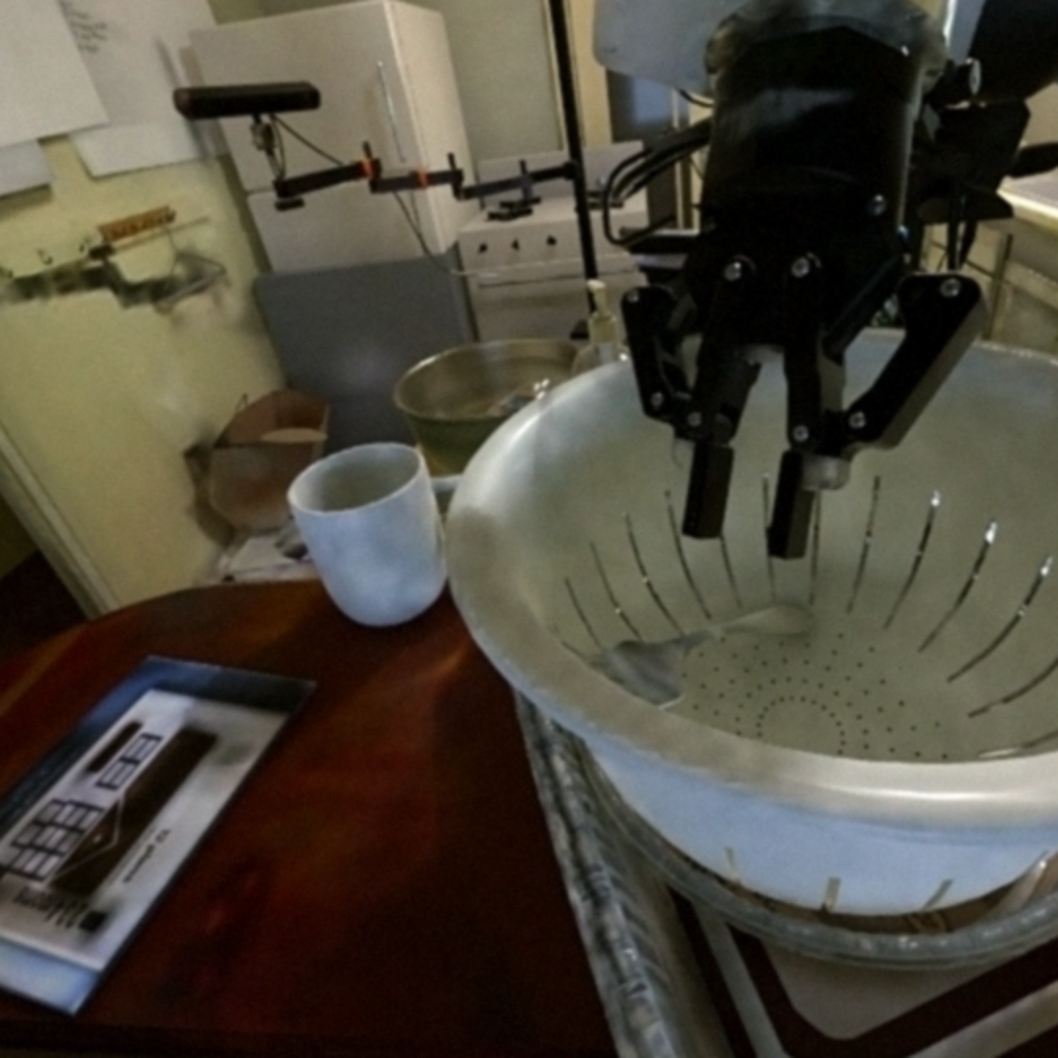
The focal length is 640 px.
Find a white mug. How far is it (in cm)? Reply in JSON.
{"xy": [337, 514], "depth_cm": 36.0}
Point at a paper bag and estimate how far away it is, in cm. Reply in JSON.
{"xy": [310, 439], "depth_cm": 201.3}
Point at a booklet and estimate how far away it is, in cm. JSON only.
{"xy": [118, 792], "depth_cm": 33.3}
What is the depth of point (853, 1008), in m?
0.23
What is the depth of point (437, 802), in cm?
31.1
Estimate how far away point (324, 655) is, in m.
0.41
